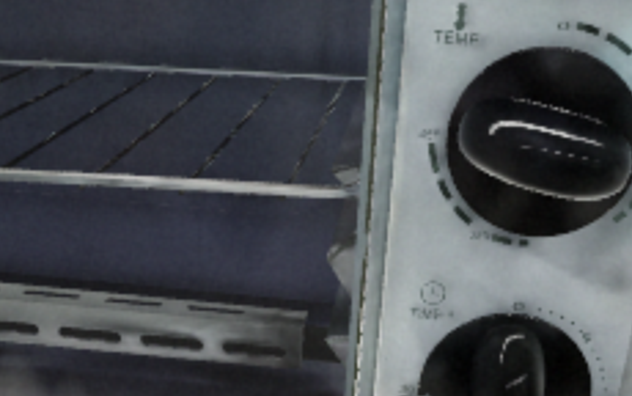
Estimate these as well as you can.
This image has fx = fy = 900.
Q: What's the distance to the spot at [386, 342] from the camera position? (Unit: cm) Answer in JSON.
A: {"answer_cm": 19}
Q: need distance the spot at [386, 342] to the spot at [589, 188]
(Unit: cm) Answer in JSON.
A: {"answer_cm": 6}
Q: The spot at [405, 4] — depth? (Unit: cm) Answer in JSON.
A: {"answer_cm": 17}
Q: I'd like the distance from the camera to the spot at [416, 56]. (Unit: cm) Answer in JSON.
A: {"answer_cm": 17}
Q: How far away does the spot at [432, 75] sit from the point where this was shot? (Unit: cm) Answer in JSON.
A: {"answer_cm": 17}
